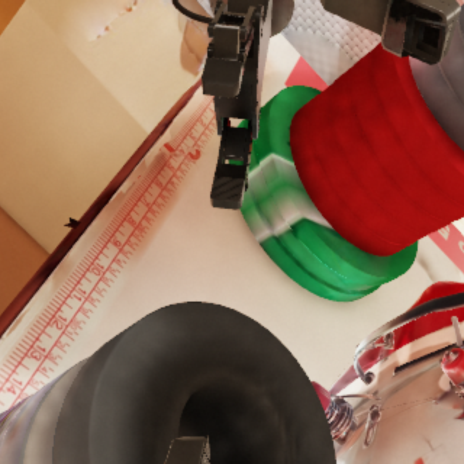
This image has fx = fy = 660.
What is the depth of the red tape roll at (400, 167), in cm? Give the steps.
Physical size ≈ 15.9 cm
Edges: (332, 83), (447, 224)
Apparent size = √((447 - 332)² + (224 - 83)²) = 182 px
Distance from the camera = focal length · physical size / apparent size = 660 · 15.9 / 182 = 57.7 cm
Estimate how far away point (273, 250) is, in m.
0.58
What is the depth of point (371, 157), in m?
0.54
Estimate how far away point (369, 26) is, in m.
0.45
